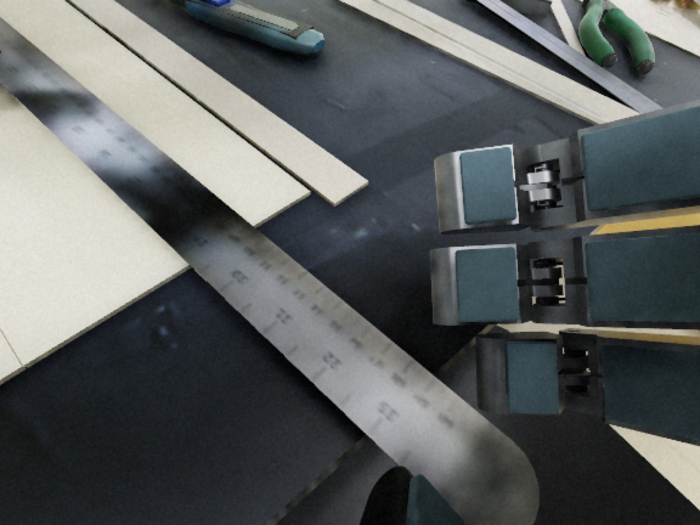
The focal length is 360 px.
Query: Estimate depth: the long cream strip near 596,101. Give it in centimetres. Use a full sentence.
Result: In camera coordinates, the long cream strip near 596,101 has a depth of 24.0 cm.
Query: Estimate depth: the teal utility knife near 276,23. Give it in centimetres. Use a full sentence.
Result: In camera coordinates, the teal utility knife near 276,23 has a depth of 26.1 cm.
Query: Estimate depth: the long steel ruler near 478,491. Give it in centimetres. Use a full sentence.
Result: In camera coordinates, the long steel ruler near 478,491 has a depth of 10.3 cm.
Query: Estimate depth: the cream board near 67,219. Give it in centimetres. Use a full sentence.
Result: In camera coordinates, the cream board near 67,219 has a depth of 16.7 cm.
Query: Estimate depth: the spot at 585,306. Give it in centimetres. Use a full sentence.
Result: In camera coordinates, the spot at 585,306 has a depth of 9.7 cm.
Query: Estimate depth: the spot at 272,137. Give it in centimetres. Use a full sentence.
Result: In camera coordinates, the spot at 272,137 has a depth of 20.4 cm.
